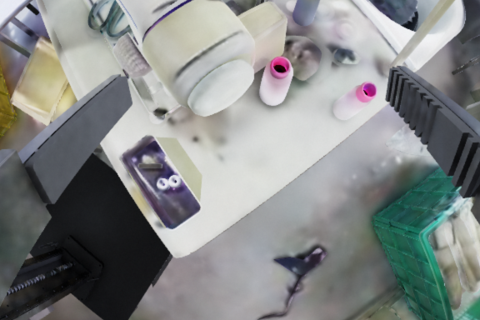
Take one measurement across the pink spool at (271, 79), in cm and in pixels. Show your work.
True size ≈ 3.8 cm
Opposite edges: (262, 76), (289, 85)
Size in the image = √((289 − 262)² + (85 − 76)²) = 28 px
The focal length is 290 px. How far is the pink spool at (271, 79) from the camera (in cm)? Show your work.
Distance = focal length × true size / size in the image = 290 × 3.8 / 28 = 39.4 cm
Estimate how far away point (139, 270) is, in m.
0.819
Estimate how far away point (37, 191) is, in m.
0.051
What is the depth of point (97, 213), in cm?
83.8
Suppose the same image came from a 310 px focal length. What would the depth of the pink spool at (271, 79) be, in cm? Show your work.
Distance = focal length × true size / size in the image = 310 × 3.8 / 28 = 42.1 cm
